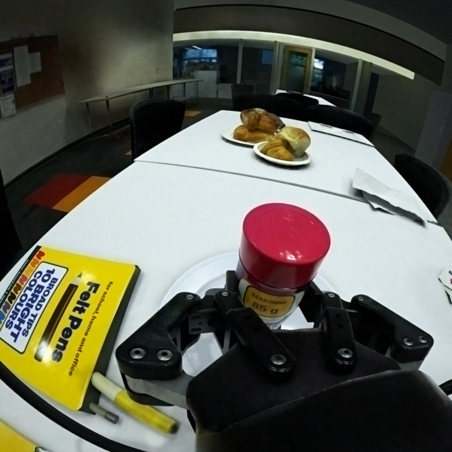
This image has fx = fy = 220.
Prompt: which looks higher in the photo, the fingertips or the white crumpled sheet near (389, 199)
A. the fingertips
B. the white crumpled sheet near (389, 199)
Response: B

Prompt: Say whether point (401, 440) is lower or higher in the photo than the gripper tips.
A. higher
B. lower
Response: B

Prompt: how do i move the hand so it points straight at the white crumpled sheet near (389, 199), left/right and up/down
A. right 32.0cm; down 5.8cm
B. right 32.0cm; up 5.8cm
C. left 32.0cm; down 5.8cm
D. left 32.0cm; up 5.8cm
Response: B

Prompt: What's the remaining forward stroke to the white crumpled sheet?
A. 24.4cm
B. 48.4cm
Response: A

